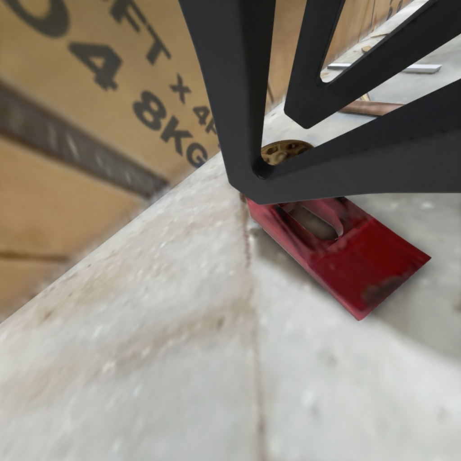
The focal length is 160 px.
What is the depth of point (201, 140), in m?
0.136
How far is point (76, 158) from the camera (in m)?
0.091
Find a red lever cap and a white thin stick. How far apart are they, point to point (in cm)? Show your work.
Red lever cap: pixel (363, 263), depth ~ 6.3 cm
White thin stick: pixel (418, 68), depth ~ 13.9 cm
Gap in the image plane ~ 18.9 cm
Depth gap = 13.9 - 6.3 = 7.6 cm
Straight-line distance = sqrt(gap in the image plane**2 + depth gap**2) = sqrt(18.9**2 + 7.6**2) = 20.4 cm
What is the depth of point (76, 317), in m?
0.090
